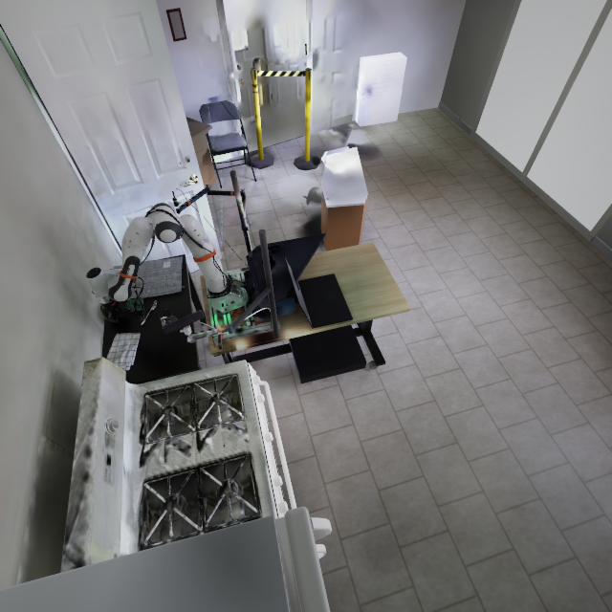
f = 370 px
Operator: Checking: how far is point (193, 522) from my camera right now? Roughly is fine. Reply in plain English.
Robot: Depth: 1.4m.
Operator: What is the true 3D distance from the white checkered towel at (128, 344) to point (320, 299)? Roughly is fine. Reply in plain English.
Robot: The distance is about 1.1m.
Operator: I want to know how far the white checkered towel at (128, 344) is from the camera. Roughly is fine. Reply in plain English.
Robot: Estimated at 2.1m.
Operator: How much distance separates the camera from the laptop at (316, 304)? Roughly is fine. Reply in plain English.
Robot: The camera is 2.2m from the laptop at (316, 304).
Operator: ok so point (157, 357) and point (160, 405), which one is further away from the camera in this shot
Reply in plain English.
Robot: Point (157, 357) is the farther one.
